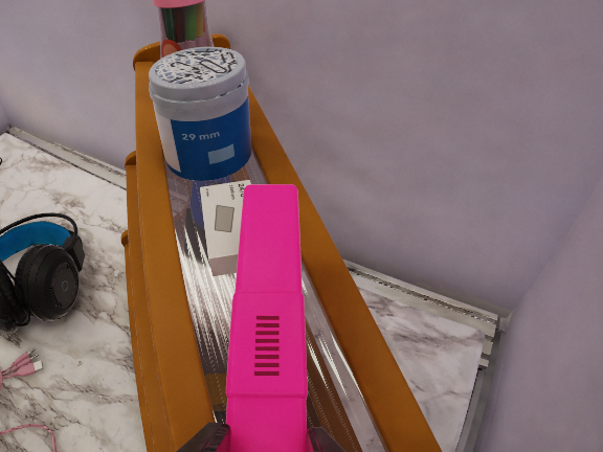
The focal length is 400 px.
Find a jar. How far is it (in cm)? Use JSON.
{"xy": [196, 142], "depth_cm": 24.1}
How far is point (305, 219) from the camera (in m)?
0.233
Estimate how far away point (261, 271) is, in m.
0.151
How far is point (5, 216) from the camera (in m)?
0.640
